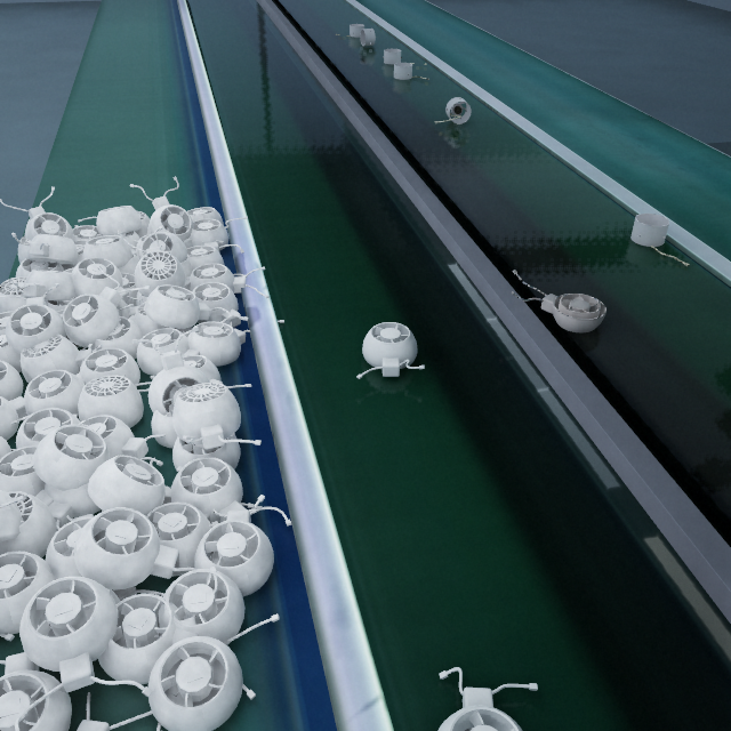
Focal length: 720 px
the open fan @ (x=573, y=313) distance from viewpoint: 87.7 cm.
the finished fan @ (x=476, y=716) depth (from camera): 47.9 cm.
depth of pixel (x=127, y=446): 71.7 cm.
pixel (x=184, y=561) range from camera: 60.6 cm.
pixel (x=569, y=276) distance to camera: 101.3 cm.
lens-to-pixel (x=682, y=279) distance: 101.0 cm.
pixel (x=711, y=420) range from camera: 75.0 cm.
closest to lens, pixel (x=600, y=211) or pixel (x=6, y=395): Pixel (x=6, y=395).
